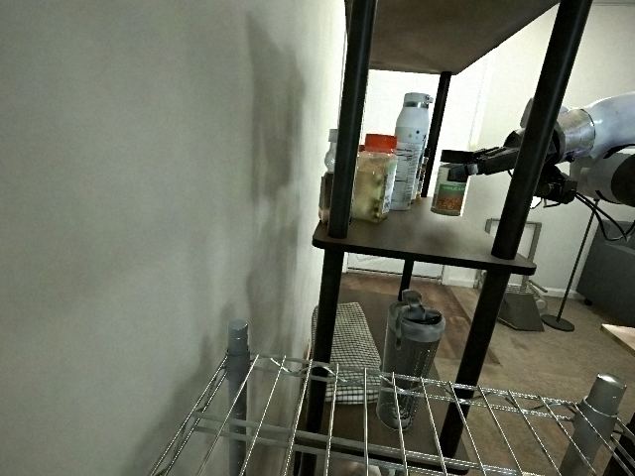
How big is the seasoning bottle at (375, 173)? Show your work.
Real span ~ 12.6 cm
Opposite edges: (369, 221), (379, 147)
Span in the image = sqrt((379 - 369)**2 + (221 - 147)**2) = 75 px
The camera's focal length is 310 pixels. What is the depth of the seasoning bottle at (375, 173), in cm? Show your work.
Distance from the camera = focal length * real span / span in the image = 310 * 12.6 / 75 = 52.1 cm
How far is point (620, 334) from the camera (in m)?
0.961
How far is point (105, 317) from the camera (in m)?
0.208
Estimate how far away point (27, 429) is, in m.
0.162
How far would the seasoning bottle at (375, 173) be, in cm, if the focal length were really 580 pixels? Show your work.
Distance from the camera = focal length * real span / span in the image = 580 * 12.6 / 75 = 97.4 cm
